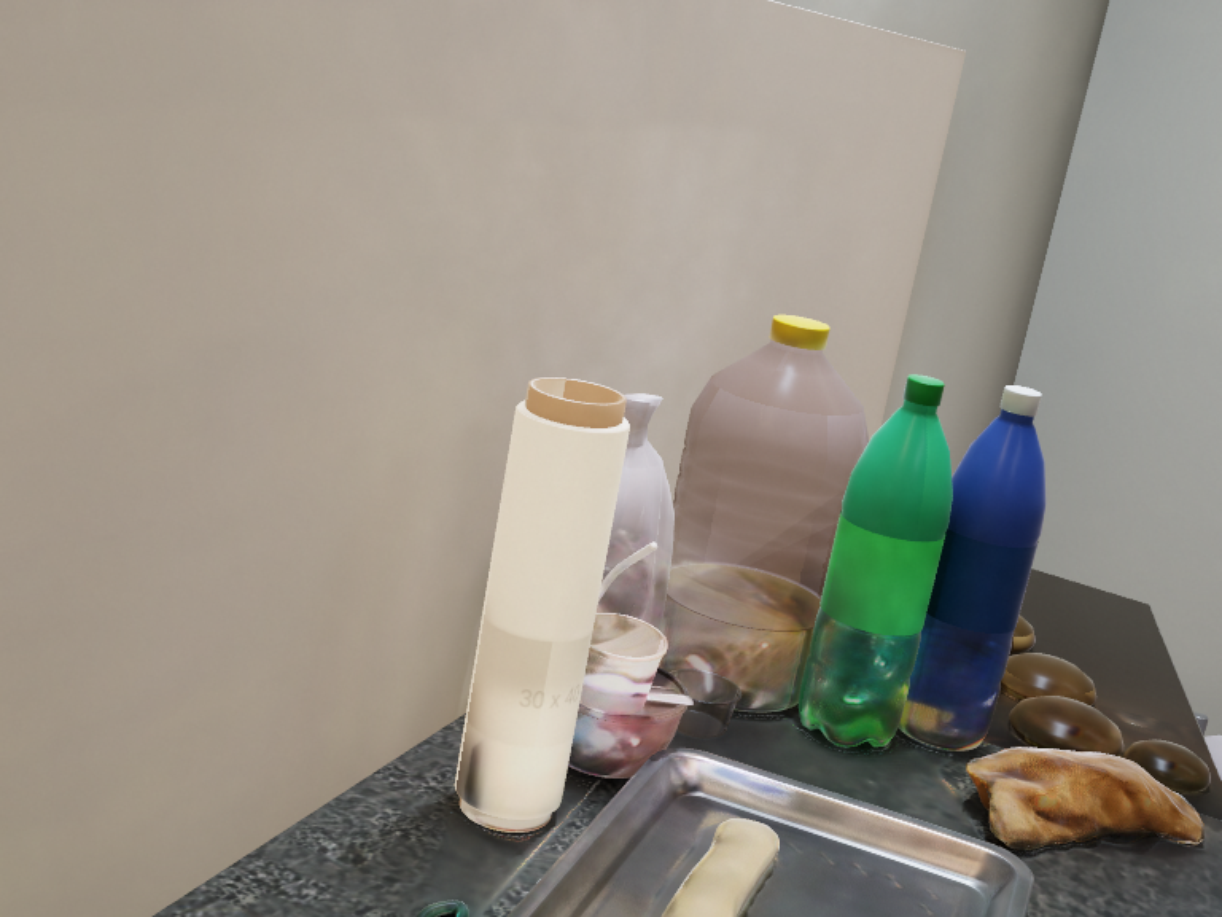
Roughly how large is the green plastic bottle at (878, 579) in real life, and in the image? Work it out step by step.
Physical span ≈ 29.7 cm
Endpoints: (839, 746), (921, 404)
Span in pixels = √((921 - 839)² + (746 - 404)²) = 352 px
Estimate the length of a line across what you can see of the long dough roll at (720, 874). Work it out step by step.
Physical span ≈ 4.1 cm
Endpoints: (699, 861), (751, 894)
Span in pixels = √((751 - 699)² + (894 - 861)²) = 62 px
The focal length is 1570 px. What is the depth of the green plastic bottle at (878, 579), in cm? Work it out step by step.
Depth = focal length × physical span / span in pixels = 1570 × 29.7 / 352 = 132.5 cm
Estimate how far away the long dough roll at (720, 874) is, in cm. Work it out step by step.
Depth = focal length × physical span / span in pixels = 1570 × 4.1 / 62 = 103.8 cm
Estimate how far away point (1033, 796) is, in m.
1.224
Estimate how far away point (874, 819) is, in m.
1.177
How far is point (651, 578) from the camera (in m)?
1.326
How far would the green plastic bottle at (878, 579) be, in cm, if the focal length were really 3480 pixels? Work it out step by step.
Depth = focal length × physical span / span in pixels = 3480 × 29.7 / 352 = 293.6 cm
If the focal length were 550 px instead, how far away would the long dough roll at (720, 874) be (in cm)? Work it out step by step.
Depth = focal length × physical span / span in pixels = 550 × 4.1 / 62 = 36.4 cm
